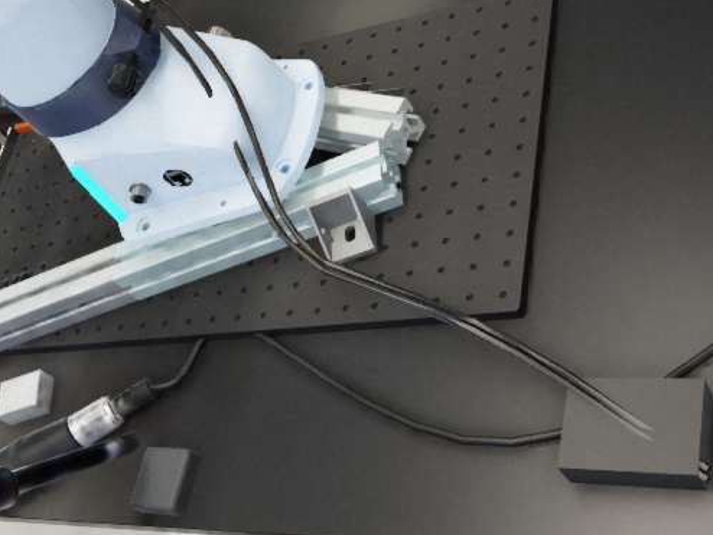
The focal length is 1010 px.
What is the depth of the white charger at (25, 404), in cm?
94.0
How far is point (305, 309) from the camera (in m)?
0.796
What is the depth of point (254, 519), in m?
0.741
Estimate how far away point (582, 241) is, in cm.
71.4
